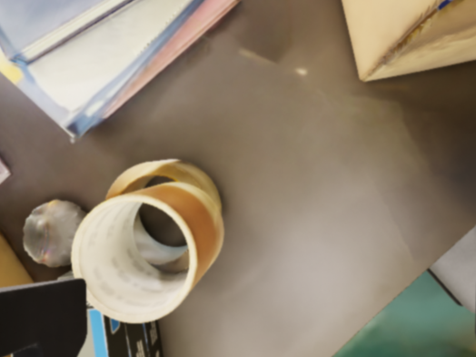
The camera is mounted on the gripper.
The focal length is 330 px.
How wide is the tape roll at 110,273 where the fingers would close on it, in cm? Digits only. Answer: 8.5
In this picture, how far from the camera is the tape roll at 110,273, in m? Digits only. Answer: 0.249
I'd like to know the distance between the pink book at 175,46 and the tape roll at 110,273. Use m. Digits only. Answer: 0.214
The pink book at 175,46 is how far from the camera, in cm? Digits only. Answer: 33.6
